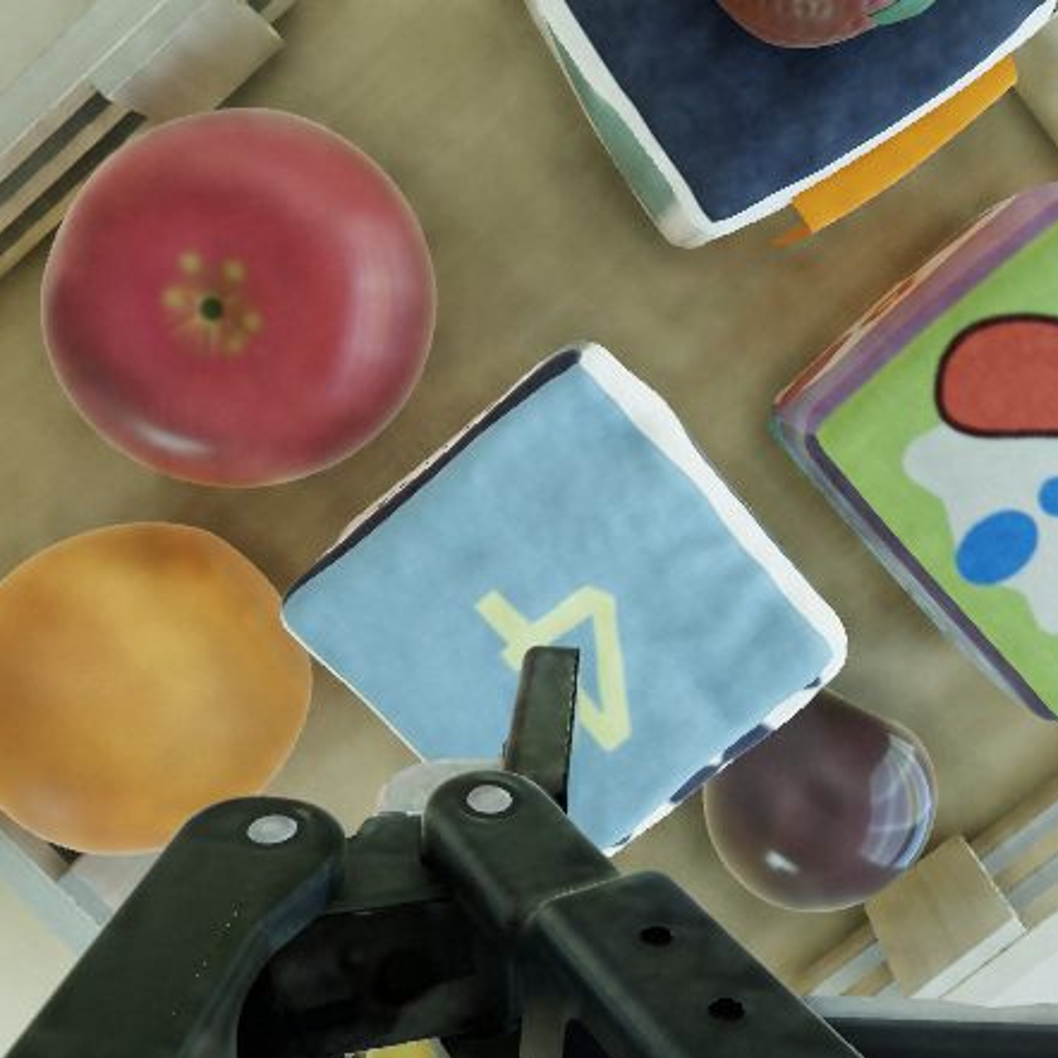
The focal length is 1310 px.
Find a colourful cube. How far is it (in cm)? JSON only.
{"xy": [992, 417], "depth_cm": 23.6}
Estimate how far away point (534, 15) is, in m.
0.292
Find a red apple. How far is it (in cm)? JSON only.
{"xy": [238, 286], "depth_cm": 24.2}
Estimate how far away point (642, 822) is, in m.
0.253
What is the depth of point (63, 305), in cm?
24.2
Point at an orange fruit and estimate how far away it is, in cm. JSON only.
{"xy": [108, 702], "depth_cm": 25.5}
